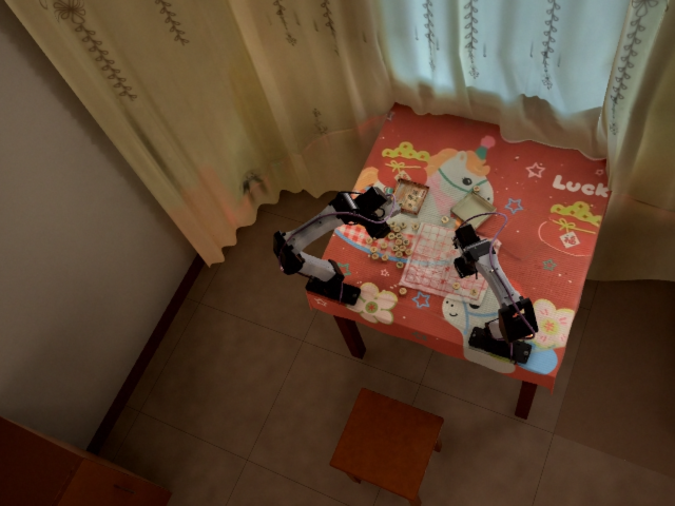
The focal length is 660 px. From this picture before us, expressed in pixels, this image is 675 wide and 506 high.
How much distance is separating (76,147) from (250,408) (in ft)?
4.592

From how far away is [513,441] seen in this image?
2.818m

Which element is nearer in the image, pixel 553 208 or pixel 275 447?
pixel 553 208

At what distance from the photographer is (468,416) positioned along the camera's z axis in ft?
9.506

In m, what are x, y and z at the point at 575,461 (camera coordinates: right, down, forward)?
(0.984, 0.862, 2.739)

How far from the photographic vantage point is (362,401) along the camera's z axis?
8.410ft

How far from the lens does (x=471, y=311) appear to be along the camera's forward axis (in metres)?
2.296

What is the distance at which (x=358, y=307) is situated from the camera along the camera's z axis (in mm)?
2378

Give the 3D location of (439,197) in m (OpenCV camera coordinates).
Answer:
(0.389, -0.212, 2.532)

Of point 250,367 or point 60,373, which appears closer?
point 60,373

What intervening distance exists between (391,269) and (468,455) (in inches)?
38.06

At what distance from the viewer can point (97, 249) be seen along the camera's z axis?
271.7cm

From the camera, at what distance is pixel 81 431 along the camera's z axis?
2.971 meters

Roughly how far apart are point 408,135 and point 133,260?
1.328 metres

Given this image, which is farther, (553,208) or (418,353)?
(418,353)

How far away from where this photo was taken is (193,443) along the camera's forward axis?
10.035 ft

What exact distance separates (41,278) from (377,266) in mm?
1249
